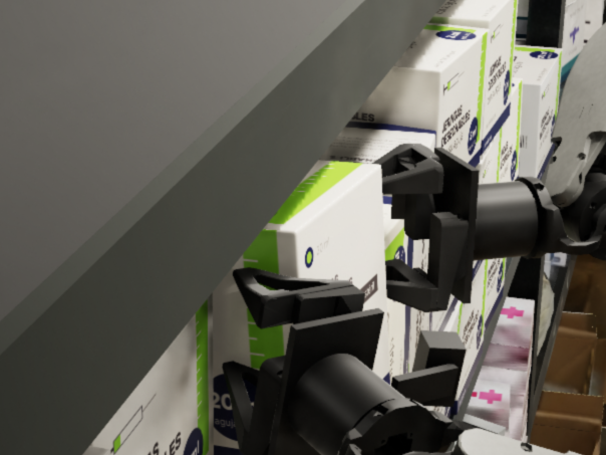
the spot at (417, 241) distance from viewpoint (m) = 1.4
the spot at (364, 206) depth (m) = 1.1
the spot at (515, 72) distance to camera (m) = 2.6
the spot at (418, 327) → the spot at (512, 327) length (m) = 1.3
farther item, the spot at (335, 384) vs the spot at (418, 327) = spot at (418, 327)
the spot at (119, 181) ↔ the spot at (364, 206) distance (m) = 0.4
